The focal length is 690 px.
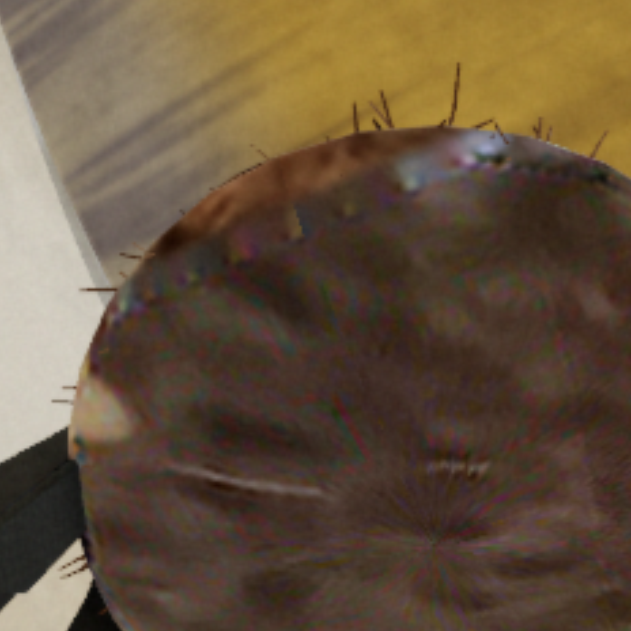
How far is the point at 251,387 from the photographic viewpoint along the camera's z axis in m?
0.069

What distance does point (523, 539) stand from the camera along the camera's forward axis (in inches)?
2.63

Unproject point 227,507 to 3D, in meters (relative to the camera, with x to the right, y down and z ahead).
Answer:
(-0.010, 0.021, 0.072)

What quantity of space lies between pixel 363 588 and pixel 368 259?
0.035 metres

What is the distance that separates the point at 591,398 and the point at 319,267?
3.0cm

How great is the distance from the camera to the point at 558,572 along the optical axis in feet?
0.219

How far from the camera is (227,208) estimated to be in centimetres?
6.8

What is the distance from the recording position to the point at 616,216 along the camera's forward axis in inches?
2.40

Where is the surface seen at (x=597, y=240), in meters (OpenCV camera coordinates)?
(0.027, -0.007, 0.061)

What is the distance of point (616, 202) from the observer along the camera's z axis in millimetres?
61

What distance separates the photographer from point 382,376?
0.218 ft

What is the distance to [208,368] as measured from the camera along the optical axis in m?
0.070

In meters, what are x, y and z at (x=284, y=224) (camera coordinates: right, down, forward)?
(-0.003, -0.009, 0.067)

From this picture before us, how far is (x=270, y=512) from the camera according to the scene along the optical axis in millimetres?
71

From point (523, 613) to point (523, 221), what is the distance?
4.2cm
